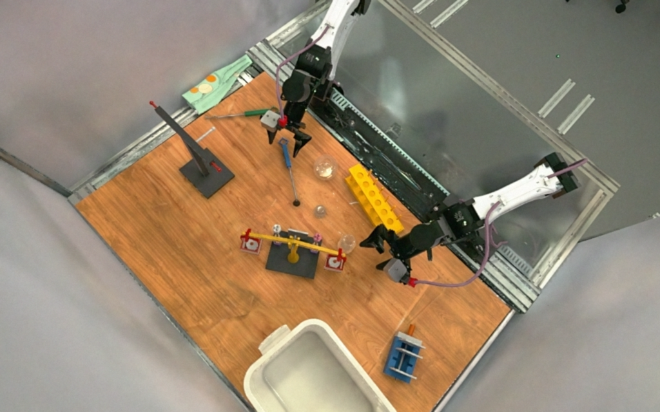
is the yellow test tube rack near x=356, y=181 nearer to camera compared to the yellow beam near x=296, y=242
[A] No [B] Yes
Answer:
A
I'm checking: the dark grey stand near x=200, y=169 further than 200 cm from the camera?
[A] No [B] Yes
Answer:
A
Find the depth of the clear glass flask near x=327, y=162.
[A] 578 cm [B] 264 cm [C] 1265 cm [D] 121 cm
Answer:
D
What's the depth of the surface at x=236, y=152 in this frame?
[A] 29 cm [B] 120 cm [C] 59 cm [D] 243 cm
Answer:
B
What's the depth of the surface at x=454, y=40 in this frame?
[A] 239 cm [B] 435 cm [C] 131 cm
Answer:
A
